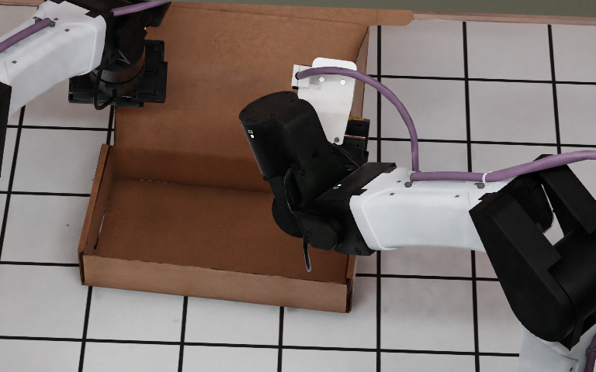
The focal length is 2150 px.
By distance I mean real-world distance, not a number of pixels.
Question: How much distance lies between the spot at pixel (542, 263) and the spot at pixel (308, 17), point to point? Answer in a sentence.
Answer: My estimate is 0.62 m.

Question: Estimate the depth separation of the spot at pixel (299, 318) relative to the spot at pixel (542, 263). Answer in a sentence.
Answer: I'd say 0.52 m.

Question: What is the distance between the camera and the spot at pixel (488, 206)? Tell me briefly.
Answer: Estimated at 1.69 m.

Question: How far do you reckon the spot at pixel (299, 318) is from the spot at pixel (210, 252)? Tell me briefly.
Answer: 0.13 m or so.

